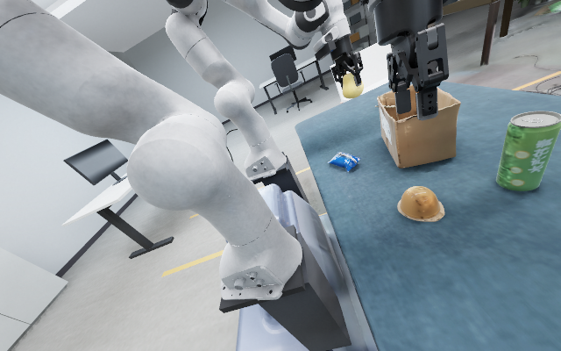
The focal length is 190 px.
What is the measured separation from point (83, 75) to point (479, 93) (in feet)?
3.522

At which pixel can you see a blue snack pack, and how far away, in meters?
[340,157], 0.664 meters

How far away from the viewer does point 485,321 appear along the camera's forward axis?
0.264 meters

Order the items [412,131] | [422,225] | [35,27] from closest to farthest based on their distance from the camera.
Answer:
[35,27]
[422,225]
[412,131]

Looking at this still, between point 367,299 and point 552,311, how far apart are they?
22.6cm

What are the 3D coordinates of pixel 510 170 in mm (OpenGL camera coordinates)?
(446, 9, -363)

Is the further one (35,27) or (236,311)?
(236,311)

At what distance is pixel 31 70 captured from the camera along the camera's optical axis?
0.622 ft

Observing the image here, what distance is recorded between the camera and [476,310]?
27.6 centimetres

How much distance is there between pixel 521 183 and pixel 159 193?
0.619 m

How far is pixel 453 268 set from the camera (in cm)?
32.4

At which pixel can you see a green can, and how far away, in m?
[530, 154], 0.328 m

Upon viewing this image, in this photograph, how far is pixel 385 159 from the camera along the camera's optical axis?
0.617 m

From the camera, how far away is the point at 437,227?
38.6cm

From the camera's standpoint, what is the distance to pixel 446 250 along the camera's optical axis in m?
0.349

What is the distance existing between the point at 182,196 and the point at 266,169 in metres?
0.632

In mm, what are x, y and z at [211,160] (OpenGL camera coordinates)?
(-81, 18, -221)

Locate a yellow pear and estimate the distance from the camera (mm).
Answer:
(351, 88), 689 mm

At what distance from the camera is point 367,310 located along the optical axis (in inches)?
12.93

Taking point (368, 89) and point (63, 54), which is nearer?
point (63, 54)
